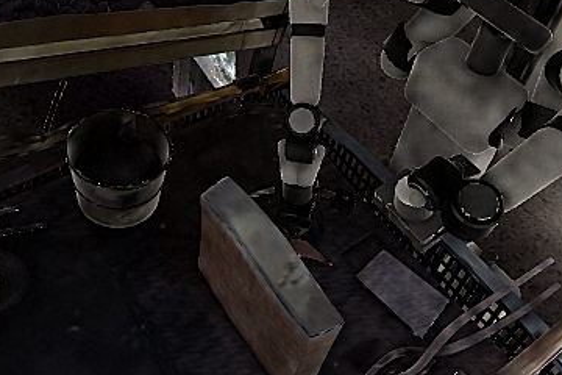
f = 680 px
Prompt: Can the hand, opened 0.2 feet, get around the metal bucket located at (108, 175)? Return a boolean.
Response: false

